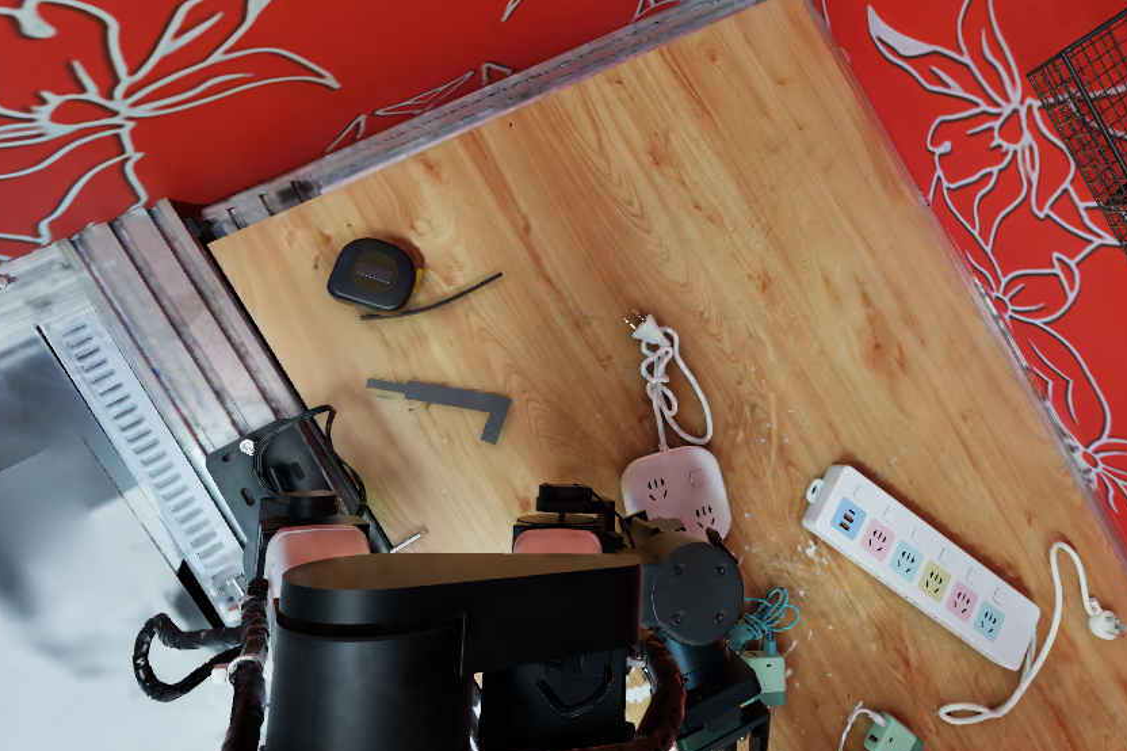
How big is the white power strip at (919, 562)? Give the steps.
Physical size ~ 31.1 cm
Endpoints: (810, 484), (1029, 641)
Apparent size = sqrt((1029 - 810)**2 + (641 - 484)**2) = 269 px
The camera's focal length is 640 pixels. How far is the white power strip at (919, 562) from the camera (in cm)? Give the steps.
Distance from the camera = focal length * physical size / apparent size = 640 * 31.1 / 269 = 74.0 cm
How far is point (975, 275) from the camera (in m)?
0.821
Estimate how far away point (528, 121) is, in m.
0.655
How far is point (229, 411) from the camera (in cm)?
55.1
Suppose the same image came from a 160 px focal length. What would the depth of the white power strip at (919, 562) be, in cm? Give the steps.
Distance from the camera = focal length * physical size / apparent size = 160 * 31.1 / 269 = 18.5 cm
